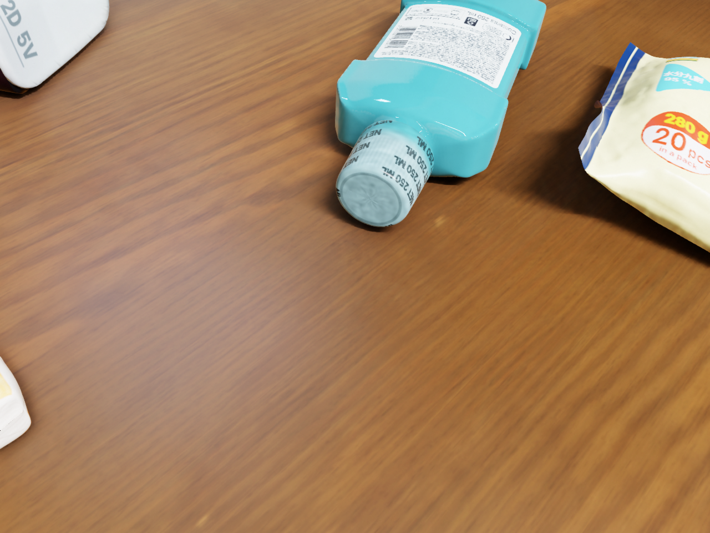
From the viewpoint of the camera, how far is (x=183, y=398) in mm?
199

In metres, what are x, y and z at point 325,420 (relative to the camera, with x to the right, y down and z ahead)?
(-0.009, 0.049, 0.196)

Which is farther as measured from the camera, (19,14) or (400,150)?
(19,14)

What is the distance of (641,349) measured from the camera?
8.64 inches

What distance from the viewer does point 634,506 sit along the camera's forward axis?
18.2 cm

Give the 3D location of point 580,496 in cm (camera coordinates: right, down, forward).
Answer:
(6.7, 6.8, 18.3)

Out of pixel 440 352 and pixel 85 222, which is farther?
pixel 85 222

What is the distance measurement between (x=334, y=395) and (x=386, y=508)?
0.130 ft

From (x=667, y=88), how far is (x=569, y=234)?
0.08 meters

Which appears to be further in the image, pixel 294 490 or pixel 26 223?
pixel 26 223

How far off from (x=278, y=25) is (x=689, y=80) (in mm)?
218

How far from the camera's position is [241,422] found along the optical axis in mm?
194

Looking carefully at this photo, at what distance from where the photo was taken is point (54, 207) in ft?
0.83

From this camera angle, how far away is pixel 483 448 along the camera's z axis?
19.2 centimetres

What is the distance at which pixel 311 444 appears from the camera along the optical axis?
0.625 feet

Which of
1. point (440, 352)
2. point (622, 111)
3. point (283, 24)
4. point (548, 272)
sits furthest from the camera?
point (283, 24)

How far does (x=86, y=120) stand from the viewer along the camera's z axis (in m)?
0.29

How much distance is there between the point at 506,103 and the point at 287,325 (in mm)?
133

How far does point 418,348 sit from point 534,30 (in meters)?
0.19

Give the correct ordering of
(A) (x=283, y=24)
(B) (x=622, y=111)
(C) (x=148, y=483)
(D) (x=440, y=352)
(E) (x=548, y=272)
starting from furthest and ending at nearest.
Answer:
1. (A) (x=283, y=24)
2. (B) (x=622, y=111)
3. (E) (x=548, y=272)
4. (D) (x=440, y=352)
5. (C) (x=148, y=483)

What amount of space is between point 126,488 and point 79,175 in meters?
0.14

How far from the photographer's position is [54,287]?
22.6cm

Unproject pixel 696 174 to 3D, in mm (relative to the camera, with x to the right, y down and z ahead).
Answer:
(128, -34, 233)
